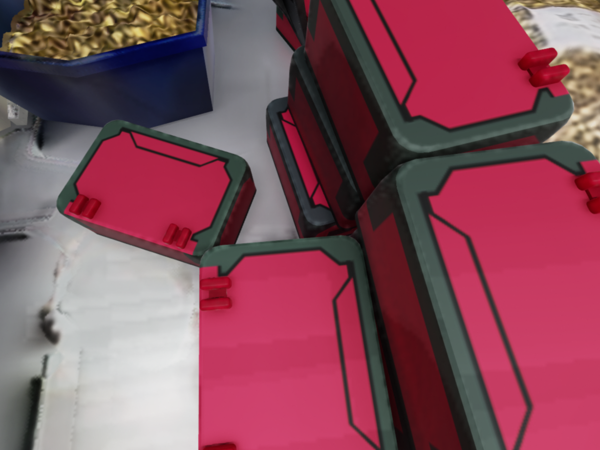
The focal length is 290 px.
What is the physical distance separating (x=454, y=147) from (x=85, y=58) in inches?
7.70

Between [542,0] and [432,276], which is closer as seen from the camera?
[432,276]

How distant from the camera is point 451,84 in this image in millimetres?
104

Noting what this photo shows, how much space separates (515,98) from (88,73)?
212 millimetres

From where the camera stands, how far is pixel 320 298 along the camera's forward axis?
0.394 ft

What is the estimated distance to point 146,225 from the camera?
171 millimetres

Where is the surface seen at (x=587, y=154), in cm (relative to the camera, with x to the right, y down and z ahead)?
(9.5, -2.3, 9.7)

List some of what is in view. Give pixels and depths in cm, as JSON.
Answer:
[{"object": "red case", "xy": [131, 200], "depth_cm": 17.6}]

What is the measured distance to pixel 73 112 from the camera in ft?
0.716

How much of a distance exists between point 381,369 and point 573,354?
58 millimetres

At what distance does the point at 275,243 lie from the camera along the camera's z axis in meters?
0.127

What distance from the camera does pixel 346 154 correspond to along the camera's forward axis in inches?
5.45

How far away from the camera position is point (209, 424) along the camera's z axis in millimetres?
104

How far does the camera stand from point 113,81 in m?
0.182

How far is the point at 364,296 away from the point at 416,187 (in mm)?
53

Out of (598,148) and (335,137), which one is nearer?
(335,137)

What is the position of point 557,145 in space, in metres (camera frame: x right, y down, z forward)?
(0.086, -0.027, 0.098)
